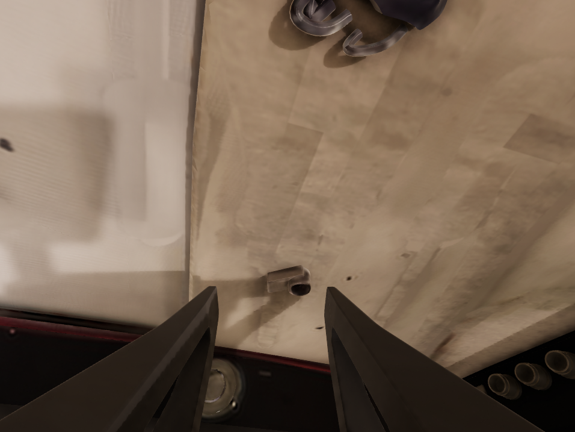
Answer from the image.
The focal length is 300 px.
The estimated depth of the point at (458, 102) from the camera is 7.8 cm.
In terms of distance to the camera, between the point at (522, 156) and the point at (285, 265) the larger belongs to the point at (285, 265).
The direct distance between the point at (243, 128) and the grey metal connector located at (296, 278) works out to 6.0 cm.
